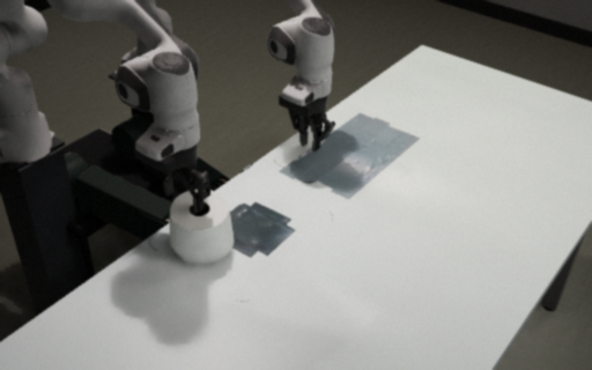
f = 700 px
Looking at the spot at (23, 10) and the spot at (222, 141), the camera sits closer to the spot at (23, 10).
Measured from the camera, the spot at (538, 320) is 2.38 m away.
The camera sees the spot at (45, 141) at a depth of 1.92 m.
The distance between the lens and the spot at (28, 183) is 1.91 m.
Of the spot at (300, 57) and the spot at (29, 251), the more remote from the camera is the spot at (29, 251).
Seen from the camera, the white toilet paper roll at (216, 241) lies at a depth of 1.48 m.
